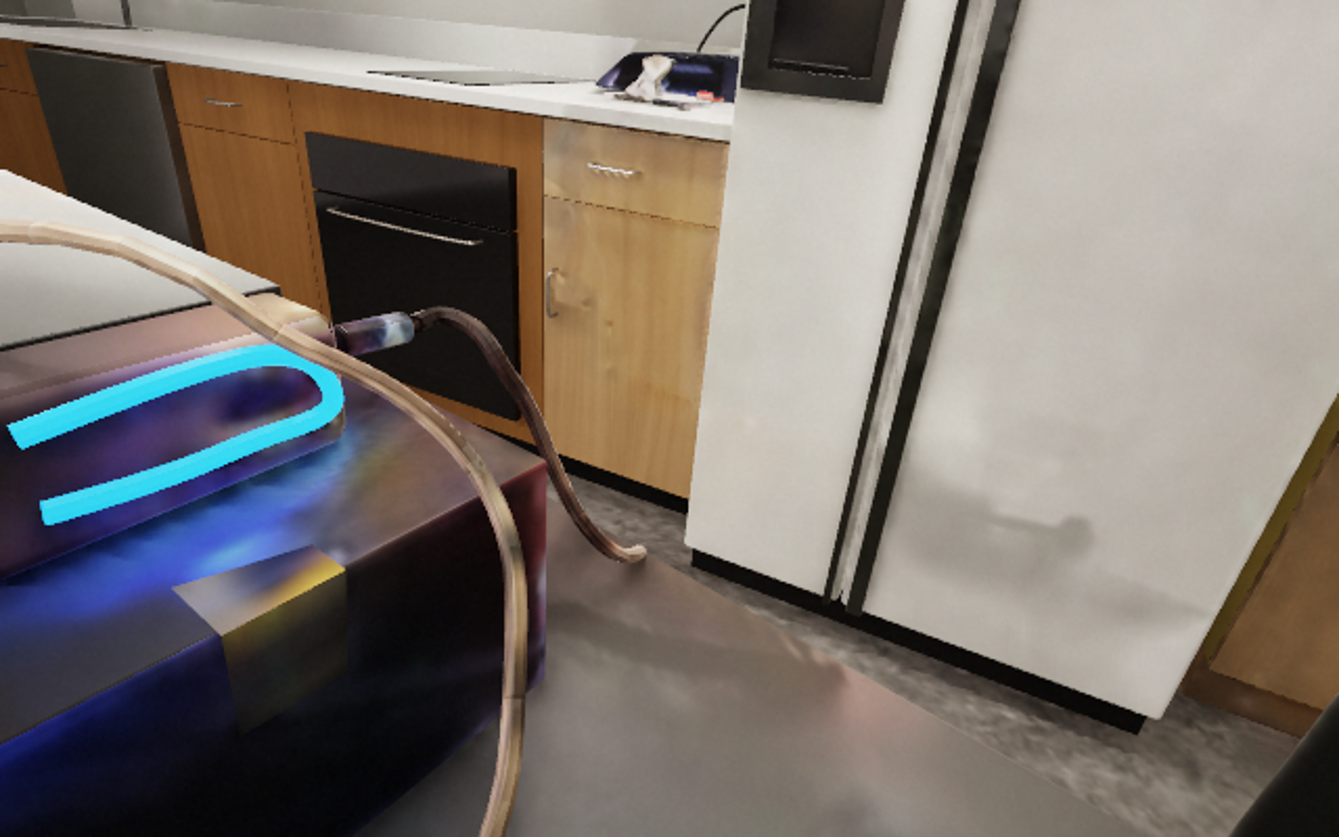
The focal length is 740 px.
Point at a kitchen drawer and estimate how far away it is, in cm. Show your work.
Location: (605, 153)
Endpoints: (627, 211), (638, 130)
Size in pixels = sqrt((638 - 627)^2 + (211 - 130)^2) = 82 px
Physical size ≈ 14.8 cm
Distance from the camera = focal length * physical size / size in pixels = 740 * 14.8 / 82 = 133.6 cm
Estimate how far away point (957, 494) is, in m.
1.19
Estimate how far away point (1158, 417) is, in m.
1.01
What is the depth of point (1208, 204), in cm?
89.9
